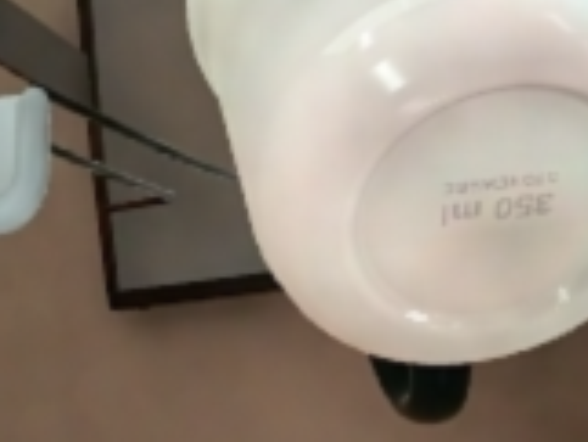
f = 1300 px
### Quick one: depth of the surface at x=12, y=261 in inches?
Estimated at 16.4 in.

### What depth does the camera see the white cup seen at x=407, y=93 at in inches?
Estimated at 8.7 in.

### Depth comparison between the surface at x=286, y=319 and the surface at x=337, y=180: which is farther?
The surface at x=286, y=319 is more distant.

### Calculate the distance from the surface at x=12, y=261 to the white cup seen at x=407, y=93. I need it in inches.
About 8.9 in, straight-line.

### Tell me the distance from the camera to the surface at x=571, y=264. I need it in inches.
Maybe 9.9 in.

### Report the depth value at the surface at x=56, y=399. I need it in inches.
16.0 in.

